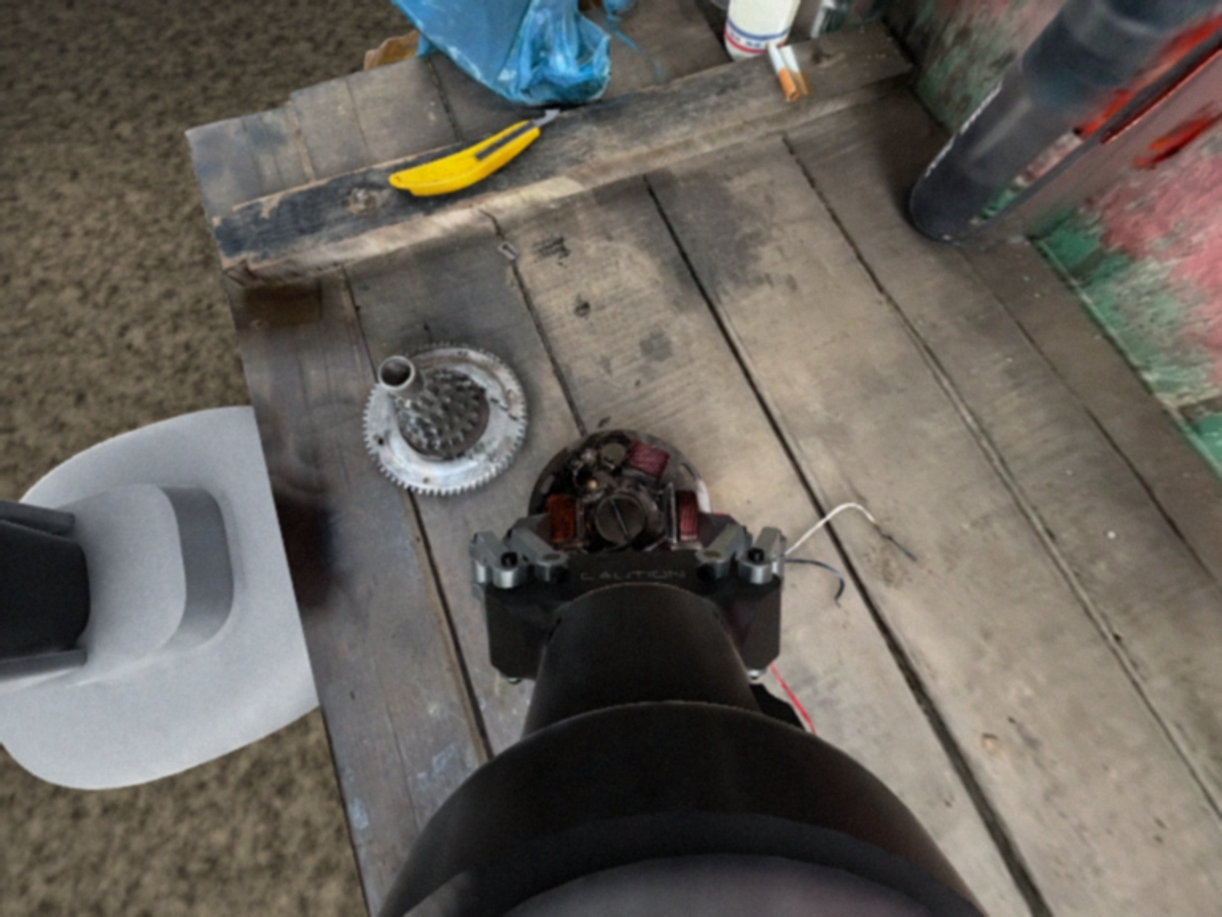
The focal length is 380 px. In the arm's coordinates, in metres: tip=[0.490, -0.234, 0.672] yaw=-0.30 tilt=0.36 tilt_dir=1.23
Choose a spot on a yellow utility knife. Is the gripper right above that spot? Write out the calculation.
Yellow utility knife: pixel (508, 144)
Where the gripper would land: (611, 532)
Error right in the image ≈ -0.090 m
Error up in the image ≈ 0.311 m
Image right, in the arm's axes = (cos(yaw), sin(yaw)) = (cos(-0.30), sin(-0.30)) = (0.955, -0.296)
Image up, in the arm's axes = (-sin(yaw), cos(yaw)) = (0.296, 0.955)
Move = error right × image right + error up × image up = -0.090 × (0.955, -0.296) + 0.311 × (0.296, 0.955) = (0.006, 0.324) m
Target = tip + move = (0.490, -0.234) + (0.006, 0.324) = (0.496, 0.090) m
Length of the move = √(0.006² + 0.324²) = 0.324 m
Lined up (within 0.02 m)? 0.324 ≥ 0.02, so no
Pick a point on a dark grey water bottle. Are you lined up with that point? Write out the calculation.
Dark grey water bottle: pixel (1071, 107)
Where the gripper would land: (611, 532)
Error right in the image ≈ 0.273 m
Error up in the image ≈ 0.236 m
Image right, in the arm's axes = (cos(yaw), sin(yaw)) = (cos(-0.30), sin(-0.30)) = (0.955, -0.296)
Image up, in the arm's axes = (-sin(yaw), cos(yaw)) = (0.296, 0.955)
Move = error right × image right + error up × image up = 0.273 × (0.955, -0.296) + 0.236 × (0.296, 0.955) = (0.331, 0.145) m
Target = tip + move = (0.490, -0.234) + (0.331, 0.145) = (0.821, -0.089) m
Length of the move = √(0.331² + 0.145²) = 0.361 m
Lined up (within 0.02 m)? 0.361 ≥ 0.02, so no
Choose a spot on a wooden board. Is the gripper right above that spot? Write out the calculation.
Wooden board: pixel (638, 139)
Where the gripper would land: (611, 532)
Error right in the image ≈ 0.022 m
Error up in the image ≈ 0.334 m
Image right, in the arm's axes = (cos(yaw), sin(yaw)) = (cos(-0.30), sin(-0.30)) = (0.955, -0.296)
Image up, in the arm's axes = (-sin(yaw), cos(yaw)) = (0.296, 0.955)
Move = error right × image right + error up × image up = 0.022 × (0.955, -0.296) + 0.334 × (0.296, 0.955) = (0.120, 0.312) m
Target = tip + move = (0.490, -0.234) + (0.120, 0.312) = (0.610, 0.078) m
Length of the move = √(0.120² + 0.312²) = 0.334 m
Lined up (within 0.02 m)? 0.334 ≥ 0.02, so no
